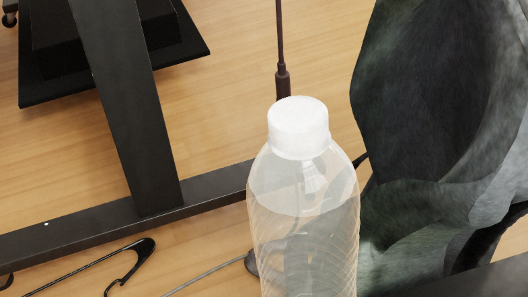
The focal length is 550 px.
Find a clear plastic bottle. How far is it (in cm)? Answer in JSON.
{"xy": [298, 264], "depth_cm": 29.4}
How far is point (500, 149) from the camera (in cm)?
24.0
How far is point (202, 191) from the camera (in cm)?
102.2
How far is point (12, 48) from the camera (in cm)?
177.7
